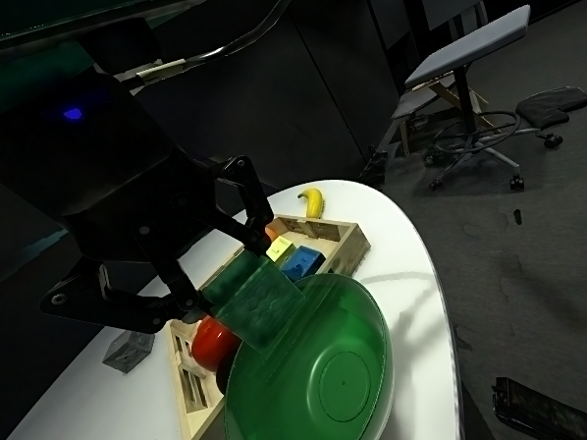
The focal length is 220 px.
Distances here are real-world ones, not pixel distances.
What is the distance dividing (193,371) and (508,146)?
1958 millimetres

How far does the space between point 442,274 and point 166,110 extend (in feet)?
4.863

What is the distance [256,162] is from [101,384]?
1.083m

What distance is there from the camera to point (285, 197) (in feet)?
2.469

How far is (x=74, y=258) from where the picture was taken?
906mm

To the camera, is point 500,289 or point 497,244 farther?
point 497,244

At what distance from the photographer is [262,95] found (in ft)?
4.600

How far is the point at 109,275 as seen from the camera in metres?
0.961

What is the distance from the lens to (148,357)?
1.654 ft

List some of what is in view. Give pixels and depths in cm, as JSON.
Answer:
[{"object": "gray cube", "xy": [120, 359], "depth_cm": 49.6}, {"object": "banana", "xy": [316, 197], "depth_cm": 52.4}, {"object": "green cube", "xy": [265, 306], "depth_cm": 18.1}]

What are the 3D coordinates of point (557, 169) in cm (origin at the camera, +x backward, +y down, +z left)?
(-92.7, -26.8, -140.0)

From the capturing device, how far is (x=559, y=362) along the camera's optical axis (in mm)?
552

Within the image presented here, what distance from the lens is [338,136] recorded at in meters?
1.911

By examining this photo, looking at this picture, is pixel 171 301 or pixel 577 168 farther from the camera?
pixel 577 168

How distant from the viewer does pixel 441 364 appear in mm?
183

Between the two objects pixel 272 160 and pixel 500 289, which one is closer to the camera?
pixel 500 289

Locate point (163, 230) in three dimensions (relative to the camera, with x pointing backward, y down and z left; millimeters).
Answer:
(-154, 5, 78)

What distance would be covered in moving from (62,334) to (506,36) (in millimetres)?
1977
